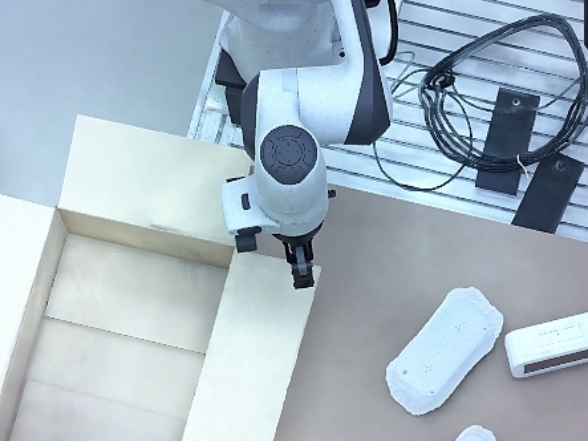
Q1. depth of the white elongated block at <420, 392>
(in m)
A1. ~4.48 m

Q2. Find the depth of the white clock at <556, 348>. (in m)
A2. ~4.46 m

Q3. What's the range from the camera to point <35, 267> (m)?
A3. ~4.50 m

